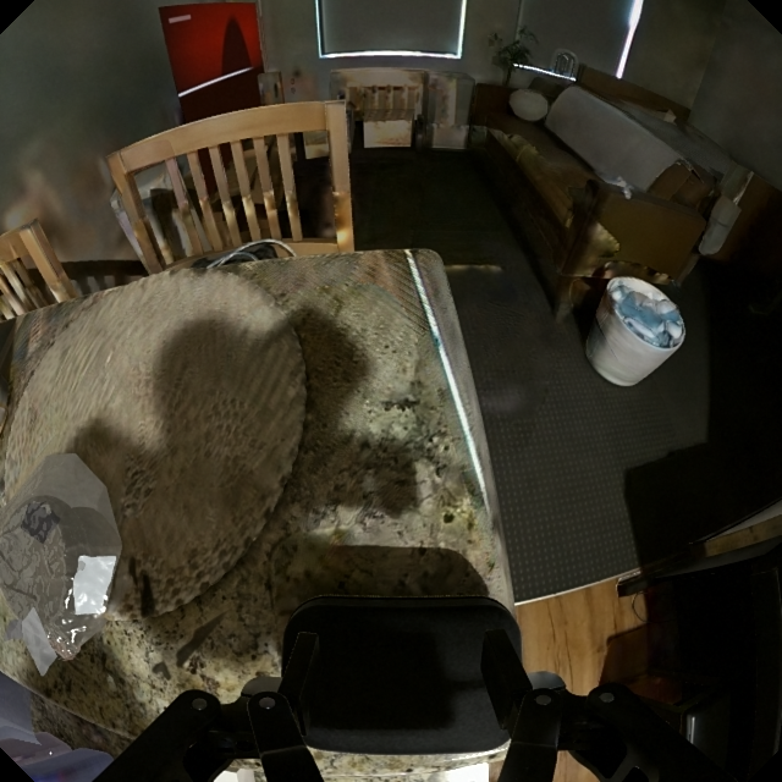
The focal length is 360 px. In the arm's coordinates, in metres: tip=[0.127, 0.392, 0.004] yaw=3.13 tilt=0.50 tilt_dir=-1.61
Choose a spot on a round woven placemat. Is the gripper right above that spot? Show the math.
Round woven placemat: pixel (180, 345)
Spot straight below the gripper: (398, 631)
Offset right in the image ≈ -0.209 m
Offset up in the image ≈ 0.222 m
Image right, in the arm's axes = (cos(yaw), sin(yaw)) = (cos(3.13), sin(3.13)) = (-1.000, 0.012)
Image up, in the arm's axes = (-sin(yaw), cos(yaw)) = (-0.012, -1.000)
Move = offset right × image right + offset up × image up = -0.209 × (-1.000, 0.012) + 0.222 × (-0.012, -1.000) = (0.206, -0.225) m
Goal = tip + move = (0.127, 0.392) + (0.206, -0.225) = (0.333, 0.167) m
Distance to move = √(0.206² + (-0.225)²) = 0.305 m
Lined up (within 0.02 m)? 0.305 ≥ 0.02, so no
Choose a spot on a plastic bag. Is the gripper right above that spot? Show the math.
Plastic bag: pixel (65, 600)
Spot straight below the gripper: (398, 631)
Offset right in the image ≈ -0.254 m
Offset up in the image ≈ -0.030 m (as if seen from straight overhead; perspective puts the point's pixel above the landing spot)
Image right, in the arm's axes = (cos(yaw), sin(yaw)) = (cos(3.13), sin(3.13)) = (-1.000, 0.012)
Image up, in the arm's axes = (-sin(yaw), cos(yaw)) = (-0.012, -1.000)
Move = offset right × image right + offset up × image up = -0.254 × (-1.000, 0.012) + (-0.030) × (-0.012, -1.000) = (0.254, 0.027) m
Goal = tip + move = (0.127, 0.392) + (0.254, 0.027) = (0.381, 0.419) m
Distance to move = √(0.254² + 0.027²) = 0.255 m
Lined up (within 0.02 m)? 0.255 ≥ 0.02, so no
